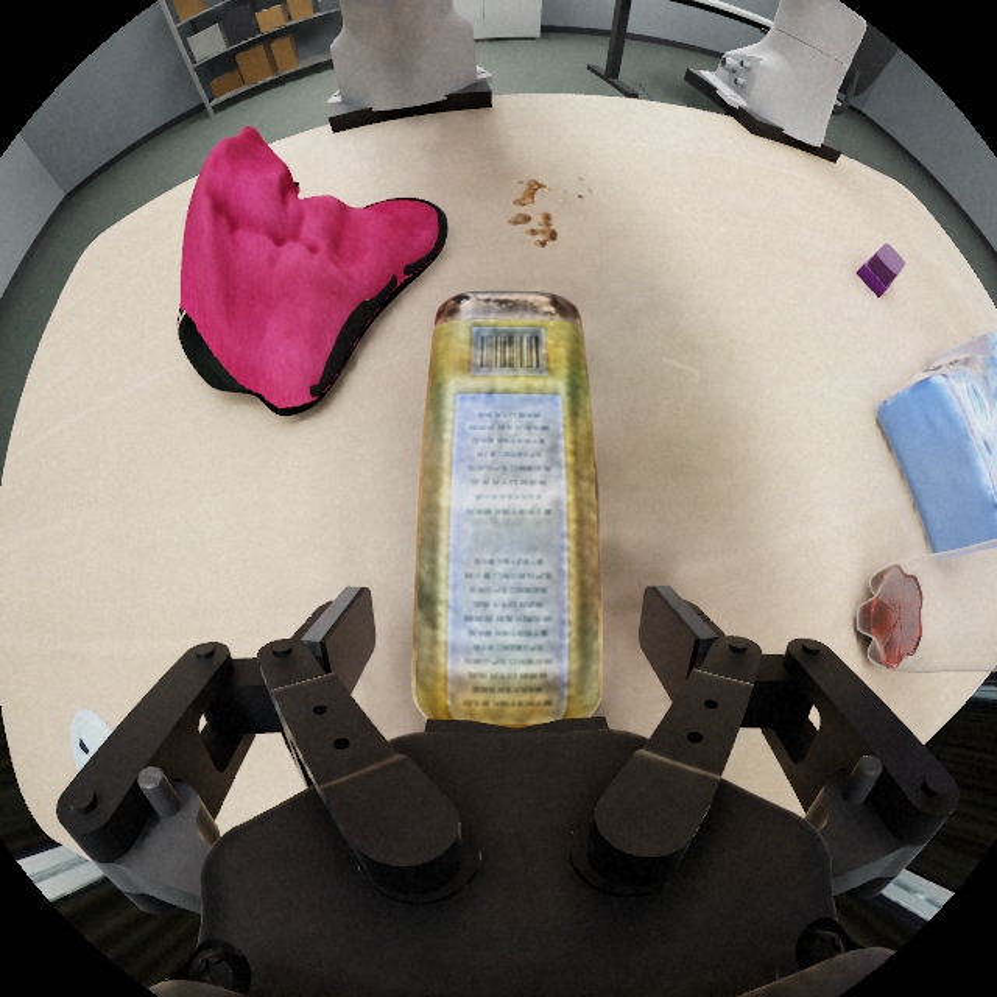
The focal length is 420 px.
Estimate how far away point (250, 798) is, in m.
0.146
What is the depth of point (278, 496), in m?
0.189
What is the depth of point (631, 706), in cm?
16.2
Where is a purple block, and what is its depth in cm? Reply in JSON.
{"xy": [882, 270], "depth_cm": 21.3}
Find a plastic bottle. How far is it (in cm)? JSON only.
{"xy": [527, 514], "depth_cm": 12.3}
